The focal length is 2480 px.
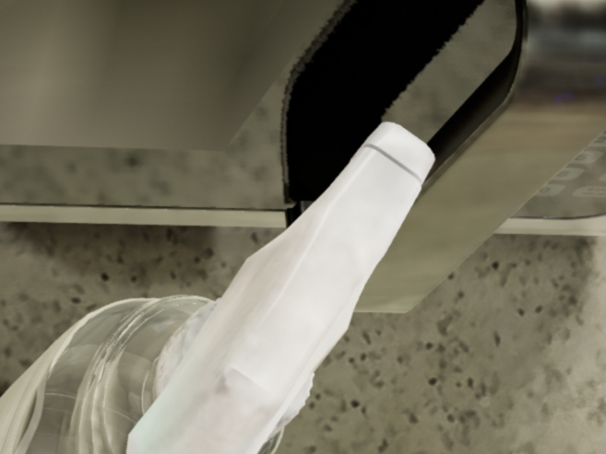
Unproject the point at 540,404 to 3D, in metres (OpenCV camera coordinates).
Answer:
(0.079, 0.059, 0.824)

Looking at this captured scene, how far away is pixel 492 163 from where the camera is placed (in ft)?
2.032

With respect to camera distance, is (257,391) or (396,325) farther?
(396,325)

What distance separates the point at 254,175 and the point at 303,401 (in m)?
0.192

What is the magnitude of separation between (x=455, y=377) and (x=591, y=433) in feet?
0.166

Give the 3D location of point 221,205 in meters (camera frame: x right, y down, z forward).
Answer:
(-0.025, -0.006, 0.754)

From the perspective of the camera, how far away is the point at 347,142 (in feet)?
2.323

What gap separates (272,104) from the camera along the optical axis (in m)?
0.675

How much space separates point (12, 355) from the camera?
0.777 meters

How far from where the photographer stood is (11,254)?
78.7 centimetres

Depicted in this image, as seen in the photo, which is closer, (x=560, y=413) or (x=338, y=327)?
(x=338, y=327)

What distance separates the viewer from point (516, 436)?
2.683 feet

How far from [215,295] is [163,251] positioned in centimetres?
2.2

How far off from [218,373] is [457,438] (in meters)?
0.317

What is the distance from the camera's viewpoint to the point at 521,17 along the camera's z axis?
22.68 inches

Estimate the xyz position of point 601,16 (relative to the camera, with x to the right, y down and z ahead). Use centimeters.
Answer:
(7.0, -4.9, 57.7)

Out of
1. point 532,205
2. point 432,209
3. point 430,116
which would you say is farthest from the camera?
point 532,205

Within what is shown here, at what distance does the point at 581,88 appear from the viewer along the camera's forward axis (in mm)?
581

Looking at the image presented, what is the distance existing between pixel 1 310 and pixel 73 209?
51 millimetres

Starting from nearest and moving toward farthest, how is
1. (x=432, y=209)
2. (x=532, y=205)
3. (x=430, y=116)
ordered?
(x=432, y=209) < (x=430, y=116) < (x=532, y=205)

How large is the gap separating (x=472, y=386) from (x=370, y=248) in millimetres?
307

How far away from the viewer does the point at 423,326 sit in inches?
32.32

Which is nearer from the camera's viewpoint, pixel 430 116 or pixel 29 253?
pixel 430 116
